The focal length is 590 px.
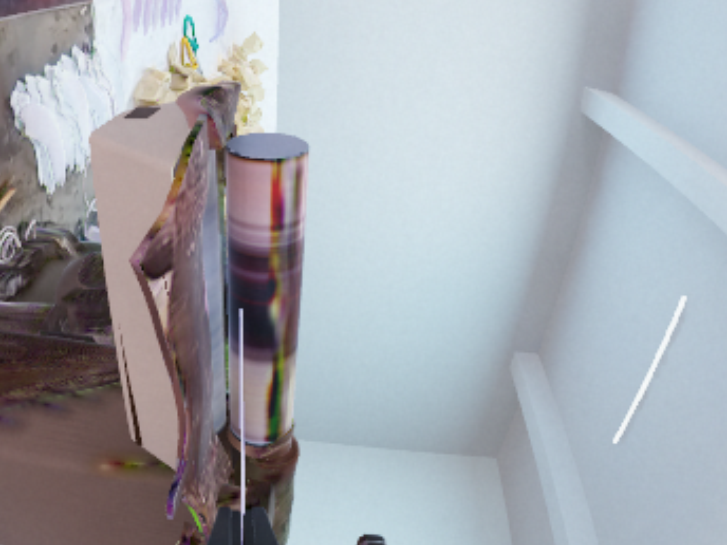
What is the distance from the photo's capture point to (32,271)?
441mm

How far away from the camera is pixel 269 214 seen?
0.805 ft

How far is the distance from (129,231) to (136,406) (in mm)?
111

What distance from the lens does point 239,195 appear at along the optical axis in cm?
24.3

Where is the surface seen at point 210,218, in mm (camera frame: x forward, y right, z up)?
(257, -68, 25)

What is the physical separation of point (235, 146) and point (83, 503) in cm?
24.7

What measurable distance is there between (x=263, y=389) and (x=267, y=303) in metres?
0.053

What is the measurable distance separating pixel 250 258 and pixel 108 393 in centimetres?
16.1

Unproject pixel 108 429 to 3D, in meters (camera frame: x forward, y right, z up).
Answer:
(0.322, -0.152, -0.095)

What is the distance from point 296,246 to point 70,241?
32.1 cm

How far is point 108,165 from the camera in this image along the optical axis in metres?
0.214

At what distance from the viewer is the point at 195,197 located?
8.08 inches

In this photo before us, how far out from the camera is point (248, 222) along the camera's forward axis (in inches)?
9.76

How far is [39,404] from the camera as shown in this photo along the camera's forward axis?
12.79 inches

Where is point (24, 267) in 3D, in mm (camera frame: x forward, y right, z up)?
(433, -281, 8)

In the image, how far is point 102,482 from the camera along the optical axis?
30.7 centimetres

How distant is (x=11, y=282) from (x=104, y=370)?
149 mm

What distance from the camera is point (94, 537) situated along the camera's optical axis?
1.128 feet
